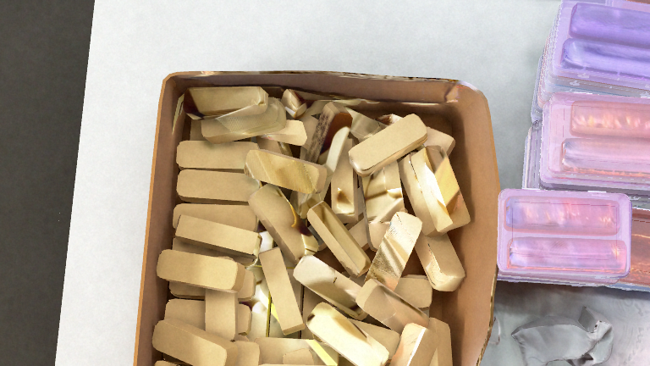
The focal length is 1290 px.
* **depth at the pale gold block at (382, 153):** 1.74 m
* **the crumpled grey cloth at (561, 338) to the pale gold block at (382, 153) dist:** 0.35 m
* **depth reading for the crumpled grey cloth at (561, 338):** 1.73 m
